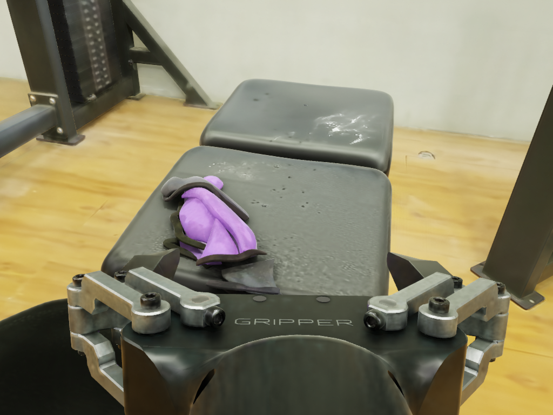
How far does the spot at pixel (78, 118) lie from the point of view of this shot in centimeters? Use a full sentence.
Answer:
The camera sees the spot at pixel (78, 118) at a depth of 151.4 centimetres.
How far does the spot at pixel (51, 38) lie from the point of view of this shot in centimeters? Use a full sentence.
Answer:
The camera sees the spot at pixel (51, 38) at a depth of 133.1 centimetres.
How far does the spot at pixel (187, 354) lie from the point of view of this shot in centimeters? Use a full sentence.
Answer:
The camera sees the spot at pixel (187, 354) at a depth of 10.9 centimetres.
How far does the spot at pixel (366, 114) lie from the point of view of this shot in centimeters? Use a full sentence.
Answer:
The camera sees the spot at pixel (366, 114) at a depth of 59.3 centimetres.
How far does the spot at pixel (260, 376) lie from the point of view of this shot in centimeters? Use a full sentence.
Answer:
The camera sees the spot at pixel (260, 376) at a depth of 8.1 centimetres.
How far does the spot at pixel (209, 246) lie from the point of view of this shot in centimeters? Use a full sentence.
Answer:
The camera sees the spot at pixel (209, 246) at a depth of 36.0 centimetres.
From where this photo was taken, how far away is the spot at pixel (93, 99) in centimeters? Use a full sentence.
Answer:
The camera sees the spot at pixel (93, 99) at a depth of 156.9 centimetres.
